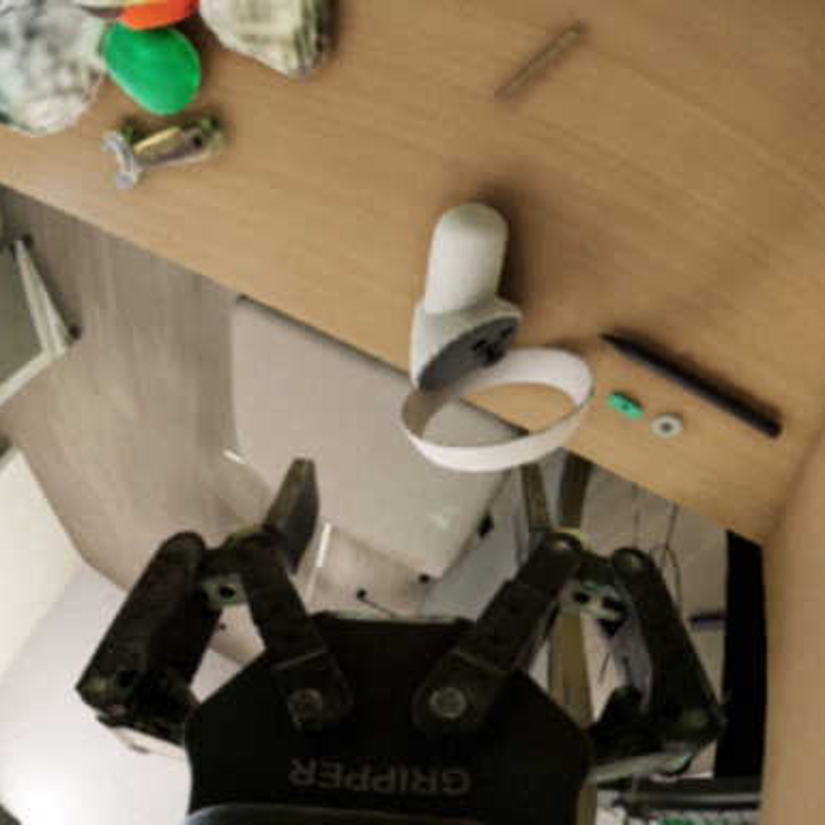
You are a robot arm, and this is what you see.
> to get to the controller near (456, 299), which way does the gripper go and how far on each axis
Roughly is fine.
2 centimetres right, 3 centimetres up, 11 centimetres forward
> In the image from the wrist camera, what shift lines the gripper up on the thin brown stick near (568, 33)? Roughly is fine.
7 centimetres right, 16 centimetres up
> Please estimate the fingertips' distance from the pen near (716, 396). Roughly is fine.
about 20 centimetres
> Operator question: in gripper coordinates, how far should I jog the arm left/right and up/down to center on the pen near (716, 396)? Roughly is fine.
17 centimetres right, 2 centimetres down
